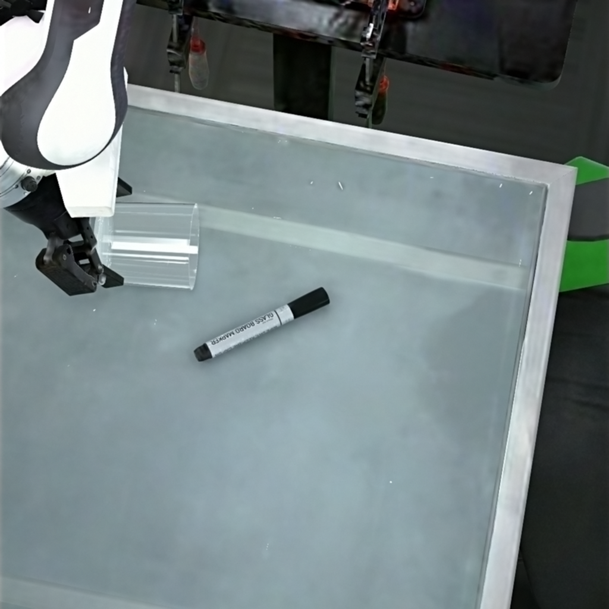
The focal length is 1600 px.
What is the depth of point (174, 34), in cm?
168.4
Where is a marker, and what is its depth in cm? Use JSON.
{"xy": [206, 350], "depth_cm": 147.8}
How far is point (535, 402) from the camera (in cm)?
147.9
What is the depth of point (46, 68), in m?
1.156
